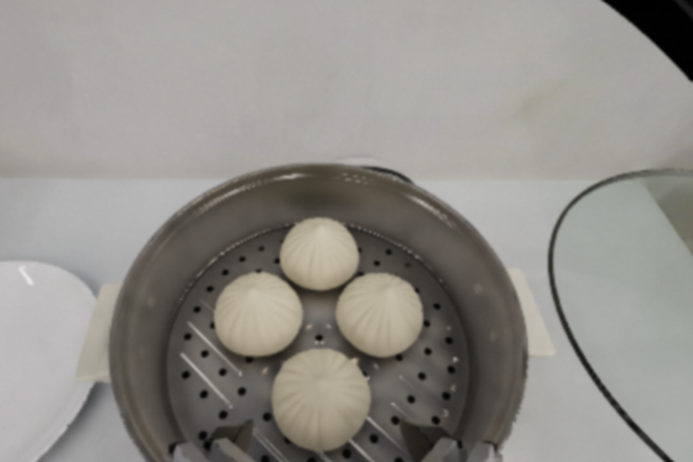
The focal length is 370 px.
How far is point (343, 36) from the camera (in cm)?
46.7
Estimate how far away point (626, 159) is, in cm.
64.5
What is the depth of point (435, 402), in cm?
30.6
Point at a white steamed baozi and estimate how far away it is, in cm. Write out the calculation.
Pixel: (368, 306)
Edges: (349, 283), (411, 344)
Size in pixels = √((411 - 349)² + (344 - 283)²) = 87 px
Physical size ≈ 7.4 cm
Depth = focal length × physical size / size in pixels = 370 × 7.4 / 87 = 31.5 cm
